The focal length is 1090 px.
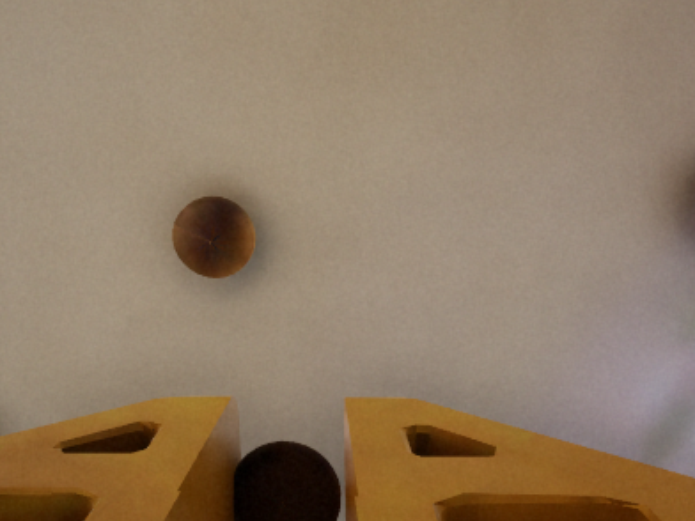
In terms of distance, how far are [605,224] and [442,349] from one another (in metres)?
0.021

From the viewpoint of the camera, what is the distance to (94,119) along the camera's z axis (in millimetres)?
111

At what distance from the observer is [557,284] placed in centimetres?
10.7

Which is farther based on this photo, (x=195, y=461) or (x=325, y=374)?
(x=325, y=374)

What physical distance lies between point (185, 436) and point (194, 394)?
0.050 m

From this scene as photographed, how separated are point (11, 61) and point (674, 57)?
0.065 m

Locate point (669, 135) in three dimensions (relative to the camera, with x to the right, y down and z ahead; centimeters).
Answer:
(3.0, -1.2, 10.0)

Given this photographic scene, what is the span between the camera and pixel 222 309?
0.114 metres

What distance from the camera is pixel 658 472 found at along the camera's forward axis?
0.062 meters

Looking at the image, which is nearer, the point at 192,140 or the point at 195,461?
the point at 195,461

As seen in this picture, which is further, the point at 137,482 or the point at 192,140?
the point at 192,140

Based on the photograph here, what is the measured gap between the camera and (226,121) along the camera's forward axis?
0.108 meters

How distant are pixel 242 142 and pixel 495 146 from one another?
0.99 inches

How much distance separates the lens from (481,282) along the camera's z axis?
0.108m

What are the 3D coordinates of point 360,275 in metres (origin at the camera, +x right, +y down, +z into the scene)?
(0.001, 0.002, 0.110)

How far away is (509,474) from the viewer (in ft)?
0.202

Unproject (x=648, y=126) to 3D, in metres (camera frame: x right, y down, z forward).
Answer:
(0.028, -0.012, 0.101)

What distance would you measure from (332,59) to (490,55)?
15 millimetres

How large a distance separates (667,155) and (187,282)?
0.050 m

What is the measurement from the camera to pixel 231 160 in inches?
4.30

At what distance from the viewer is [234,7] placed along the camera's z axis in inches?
4.12
